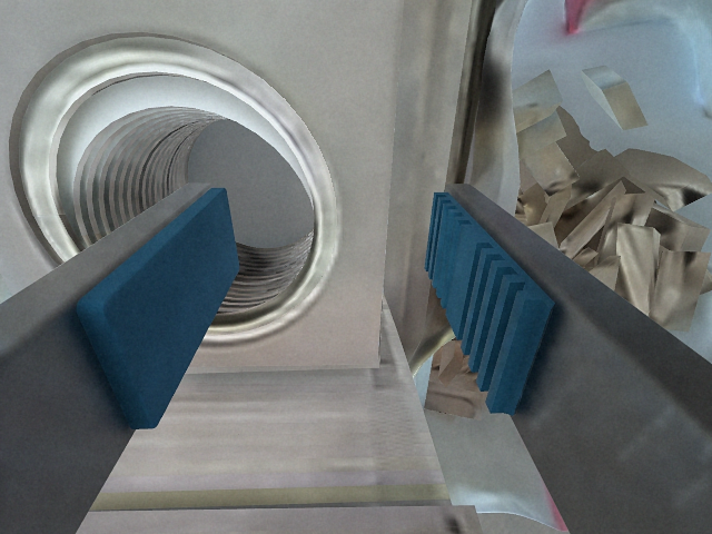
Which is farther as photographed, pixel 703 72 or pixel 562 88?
pixel 562 88

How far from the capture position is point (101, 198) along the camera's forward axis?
0.12m

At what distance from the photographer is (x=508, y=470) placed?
16.00 inches

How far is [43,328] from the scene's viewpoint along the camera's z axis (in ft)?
0.11

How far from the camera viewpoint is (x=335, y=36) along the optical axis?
0.271 ft

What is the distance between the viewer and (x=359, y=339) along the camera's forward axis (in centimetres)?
13.0

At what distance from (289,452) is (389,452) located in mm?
35

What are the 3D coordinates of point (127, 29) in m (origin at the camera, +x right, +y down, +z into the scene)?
(-0.054, -0.056, 0.080)

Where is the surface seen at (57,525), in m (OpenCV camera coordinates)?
(-0.030, 0.026, 0.034)

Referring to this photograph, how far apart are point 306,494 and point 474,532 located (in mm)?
50

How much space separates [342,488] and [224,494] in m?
0.04

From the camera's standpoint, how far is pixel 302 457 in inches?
4.62

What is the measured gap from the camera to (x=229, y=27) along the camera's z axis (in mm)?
81

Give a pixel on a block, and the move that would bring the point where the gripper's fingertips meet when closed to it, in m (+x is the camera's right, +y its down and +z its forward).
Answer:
(682, 300), offset (0.313, 0.041, 0.237)

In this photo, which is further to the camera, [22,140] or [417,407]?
[417,407]

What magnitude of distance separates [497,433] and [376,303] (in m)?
0.41

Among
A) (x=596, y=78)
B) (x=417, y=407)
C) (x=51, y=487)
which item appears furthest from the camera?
(x=596, y=78)

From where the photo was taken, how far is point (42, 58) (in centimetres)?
8.2
